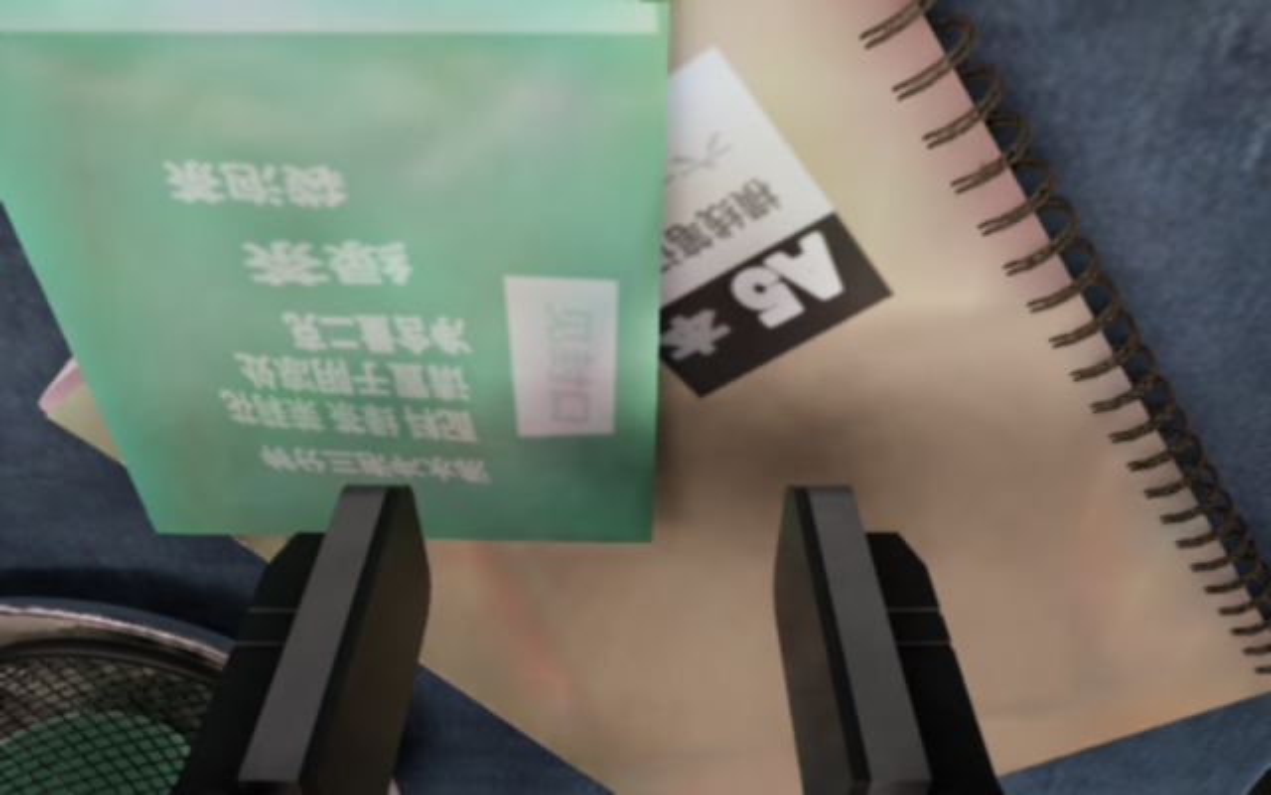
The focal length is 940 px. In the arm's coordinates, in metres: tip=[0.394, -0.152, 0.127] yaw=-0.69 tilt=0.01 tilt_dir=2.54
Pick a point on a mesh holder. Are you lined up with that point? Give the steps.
Mesh holder: at (70, 644)
Spot straight below the gripper: (610, 364)
Gap right in the picture ≈ -0.120 m
Gap up in the picture ≈ -0.087 m
Picture right, in the arm's axes = (cos(yaw), sin(yaw)) = (cos(-0.69), sin(-0.69)) = (0.771, -0.637)
Picture up, in the arm's axes = (-sin(yaw), cos(yaw)) = (0.637, 0.771)
Move = gap right × picture right + gap up × picture up = -0.120 × (0.771, -0.637) + (-0.087) × (0.637, 0.771) = (-0.148, 0.009) m
New position = tip + move = (0.394, -0.152) + (-0.148, 0.009) = (0.246, -0.143) m
Distance to move = √((-0.148)² + 0.009²) = 0.148 m
Lined up (within 0.02 m)? 0.148 ≥ 0.02, so no
